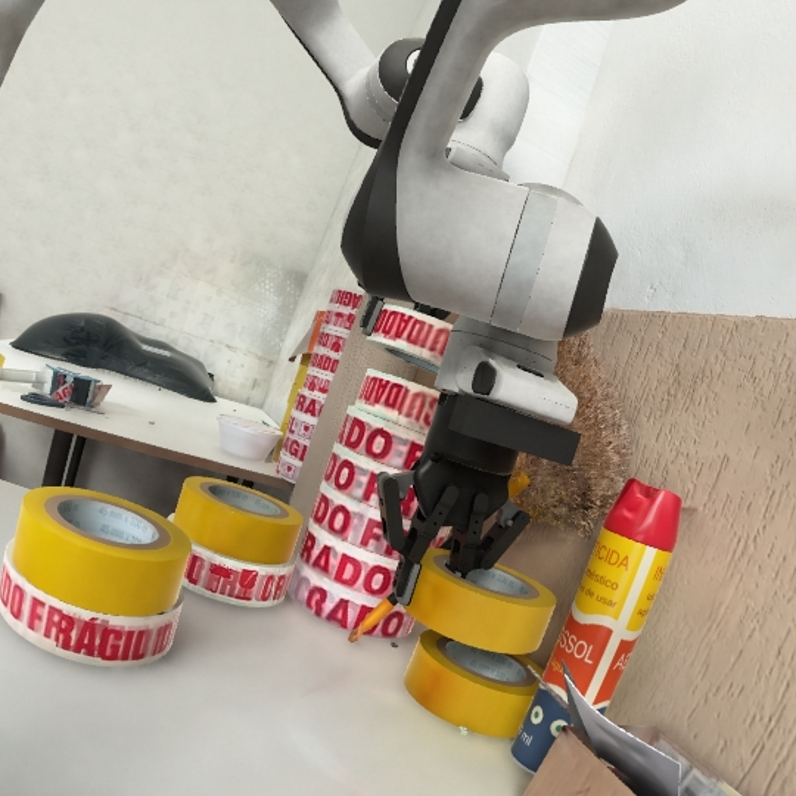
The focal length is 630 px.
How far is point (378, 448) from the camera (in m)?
0.603
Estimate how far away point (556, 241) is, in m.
0.357
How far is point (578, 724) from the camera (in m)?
0.369
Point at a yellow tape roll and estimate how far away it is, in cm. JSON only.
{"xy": [484, 615], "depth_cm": 46.5}
